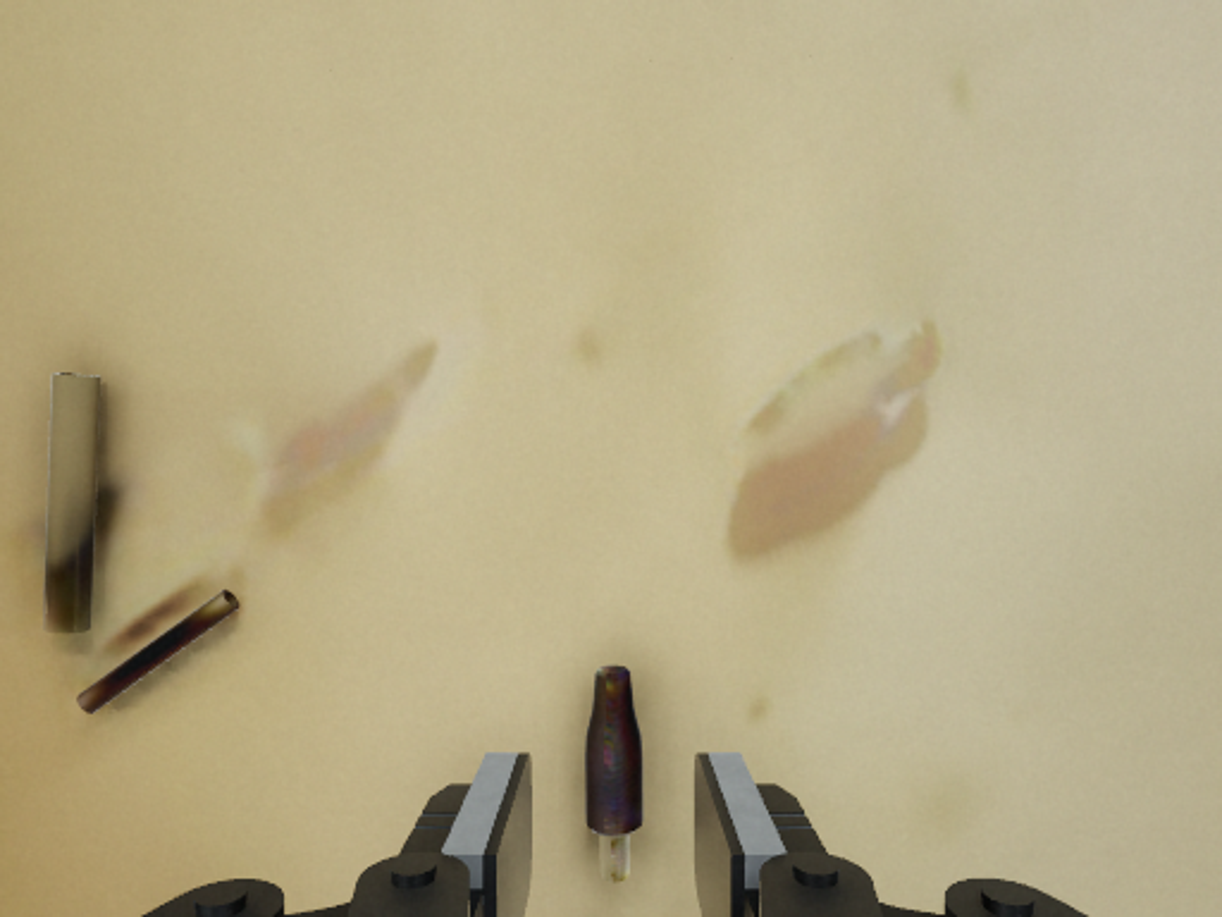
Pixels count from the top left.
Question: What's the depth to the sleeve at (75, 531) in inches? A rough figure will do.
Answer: Somewhere near 6 inches.

